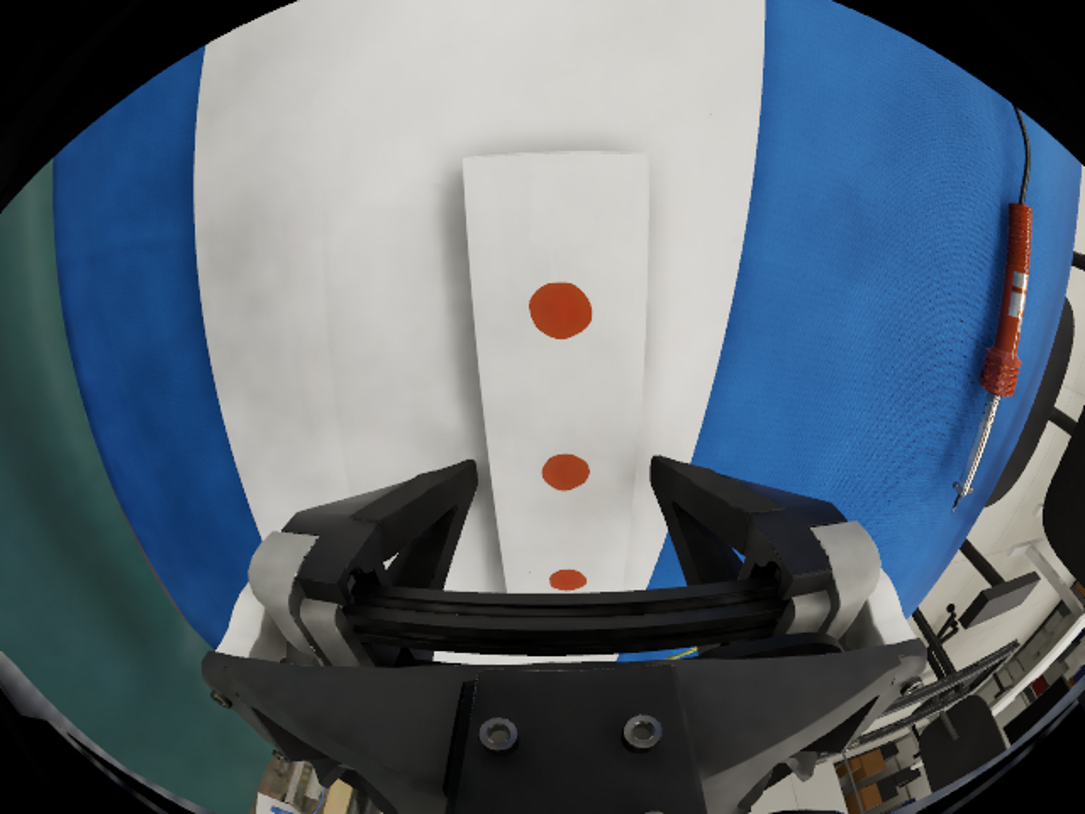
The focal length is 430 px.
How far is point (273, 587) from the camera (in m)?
0.071
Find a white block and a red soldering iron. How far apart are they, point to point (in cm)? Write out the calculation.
White block: at (546, 312), depth ~ 13.1 cm
Red soldering iron: at (1006, 338), depth ~ 13.8 cm
Offset in the image plane ~ 26.1 cm
Depth offset = 13.8 - 13.1 = 0.7 cm
Total distance = sqrt(offset in the image plane**2 + depth offset**2) = sqrt(26.1**2 + 0.7**2) = 26.1 cm
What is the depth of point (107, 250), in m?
0.145
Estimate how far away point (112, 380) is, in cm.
18.3
